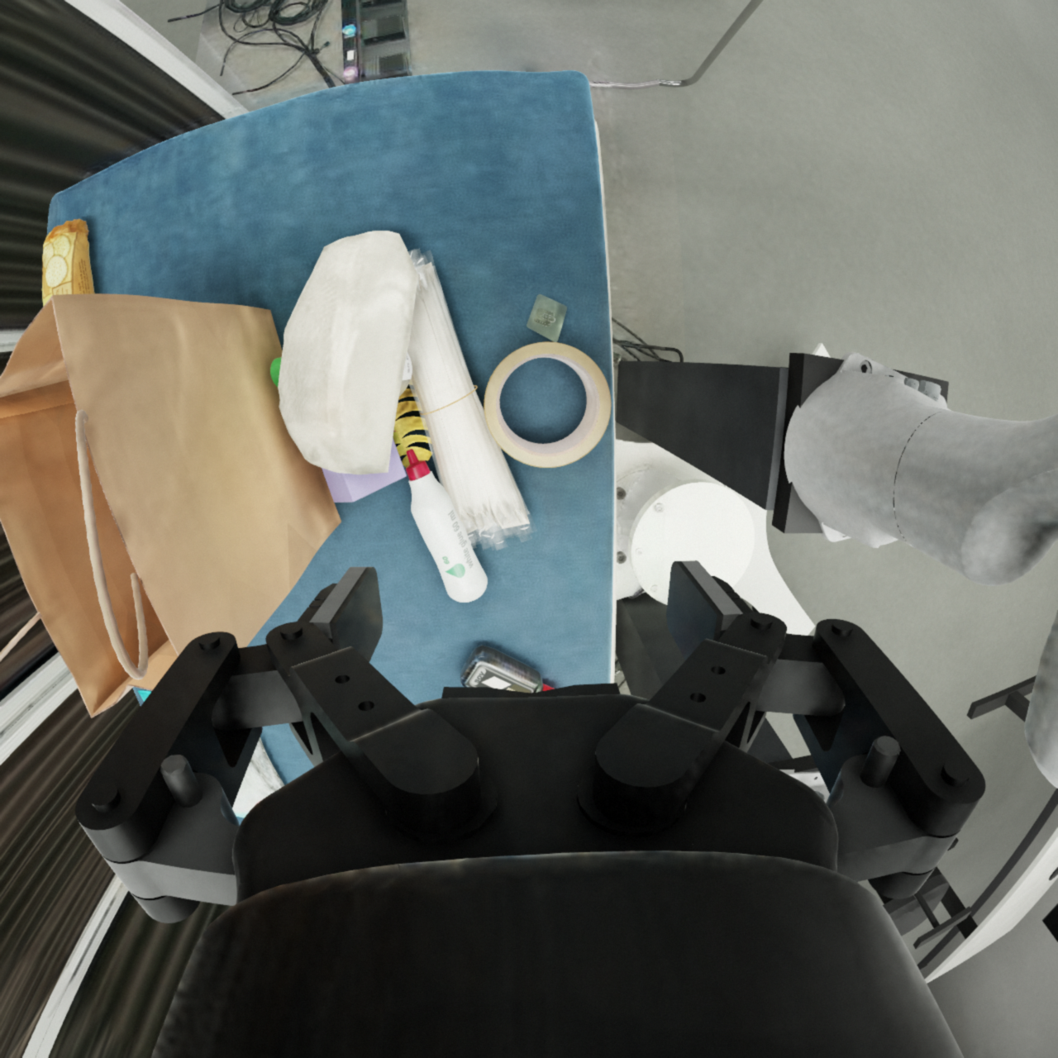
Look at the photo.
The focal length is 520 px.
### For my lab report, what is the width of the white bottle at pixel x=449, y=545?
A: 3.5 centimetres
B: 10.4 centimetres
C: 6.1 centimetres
A

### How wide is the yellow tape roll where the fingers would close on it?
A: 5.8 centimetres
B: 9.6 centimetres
B

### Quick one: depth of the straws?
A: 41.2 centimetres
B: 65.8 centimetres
A

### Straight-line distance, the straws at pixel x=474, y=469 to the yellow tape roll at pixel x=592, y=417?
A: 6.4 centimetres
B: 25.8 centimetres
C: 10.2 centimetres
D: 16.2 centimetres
C

